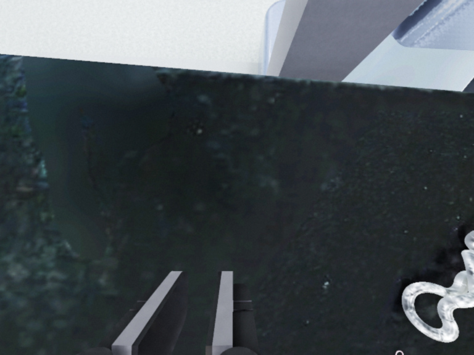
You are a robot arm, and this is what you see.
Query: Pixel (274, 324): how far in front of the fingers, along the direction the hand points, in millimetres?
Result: Approximately 95 millimeters.
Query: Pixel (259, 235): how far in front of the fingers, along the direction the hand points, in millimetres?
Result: Approximately 94 millimeters.
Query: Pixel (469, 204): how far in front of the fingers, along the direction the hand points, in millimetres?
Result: Approximately 95 millimeters.
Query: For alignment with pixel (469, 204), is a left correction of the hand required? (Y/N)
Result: N
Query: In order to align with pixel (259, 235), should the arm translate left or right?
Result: Hmm, right.
